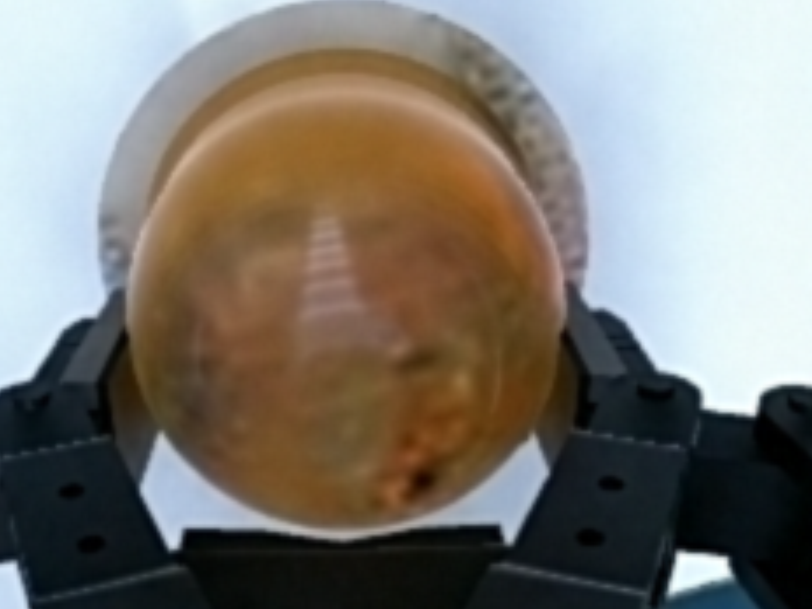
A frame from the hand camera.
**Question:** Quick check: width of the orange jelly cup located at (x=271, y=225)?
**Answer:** 8.8 centimetres

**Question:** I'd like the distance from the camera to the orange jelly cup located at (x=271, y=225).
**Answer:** 11.7 centimetres

